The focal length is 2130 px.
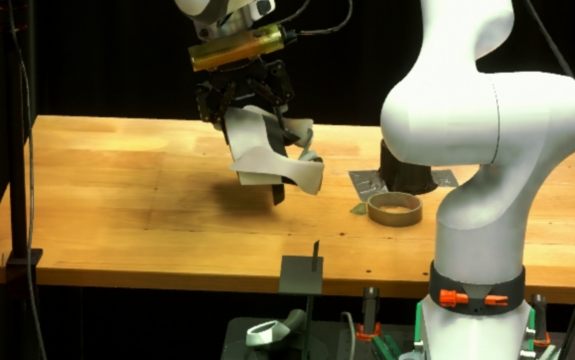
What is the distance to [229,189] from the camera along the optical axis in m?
3.291

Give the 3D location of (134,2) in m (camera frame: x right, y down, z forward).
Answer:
(-0.269, -0.312, 3.746)

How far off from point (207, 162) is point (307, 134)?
7.00 inches

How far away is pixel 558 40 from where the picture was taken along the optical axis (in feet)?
12.304

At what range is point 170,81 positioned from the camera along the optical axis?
12.554 feet

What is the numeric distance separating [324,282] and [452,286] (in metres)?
0.440

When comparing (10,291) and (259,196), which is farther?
(259,196)

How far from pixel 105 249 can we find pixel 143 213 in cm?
13.9

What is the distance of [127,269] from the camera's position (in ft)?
9.898

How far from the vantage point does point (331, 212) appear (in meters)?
3.219

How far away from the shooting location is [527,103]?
99.45 inches

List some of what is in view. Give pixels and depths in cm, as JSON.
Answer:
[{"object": "tape roll", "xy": [396, 221], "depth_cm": 316.6}, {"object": "white curved shell", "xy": [261, 155], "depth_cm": 312.9}]

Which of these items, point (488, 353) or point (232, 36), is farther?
point (232, 36)

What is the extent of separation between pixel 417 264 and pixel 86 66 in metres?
0.972

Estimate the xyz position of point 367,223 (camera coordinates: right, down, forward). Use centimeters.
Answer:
(12.0, 6.5, 318.5)

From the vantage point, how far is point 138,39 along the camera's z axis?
3784 mm

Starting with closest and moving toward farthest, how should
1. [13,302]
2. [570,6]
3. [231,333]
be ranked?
[231,333] < [13,302] < [570,6]

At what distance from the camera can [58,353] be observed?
4.029m
